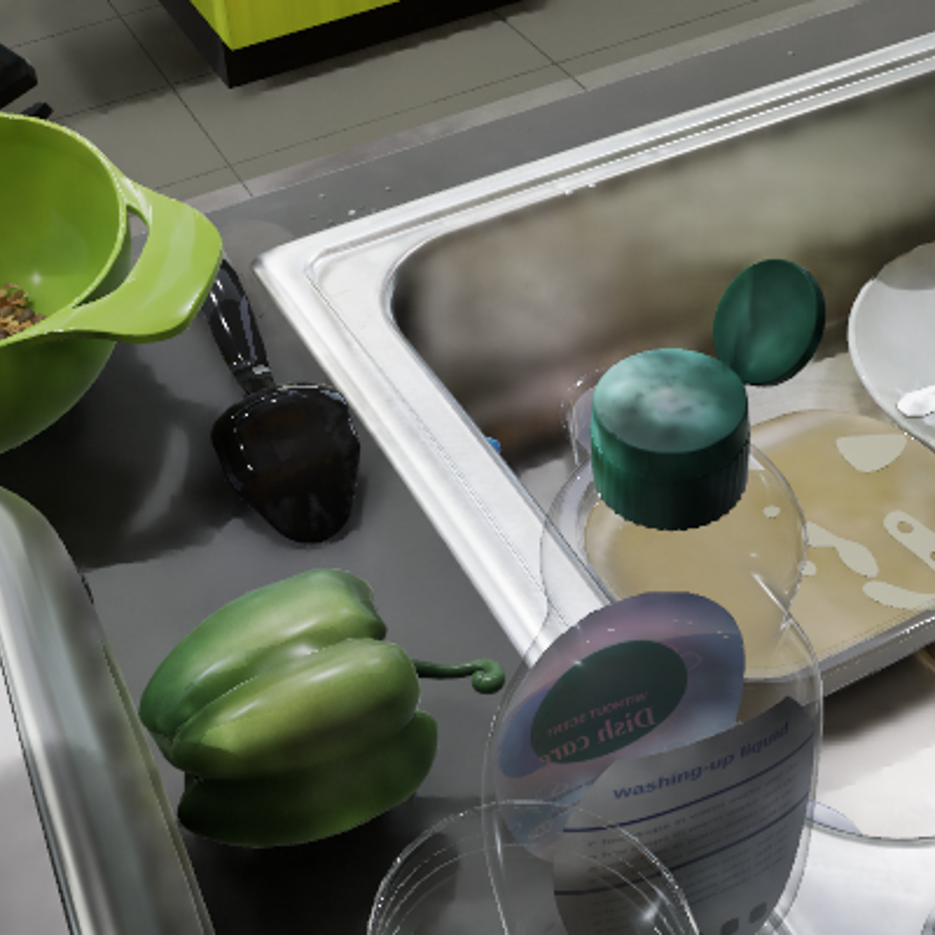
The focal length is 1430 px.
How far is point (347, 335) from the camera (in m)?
0.648
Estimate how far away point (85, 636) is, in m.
0.287
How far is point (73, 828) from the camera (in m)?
0.240
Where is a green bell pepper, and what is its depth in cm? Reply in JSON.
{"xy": [284, 711], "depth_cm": 41.8}
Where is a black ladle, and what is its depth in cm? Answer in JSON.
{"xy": [281, 473], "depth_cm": 56.6}
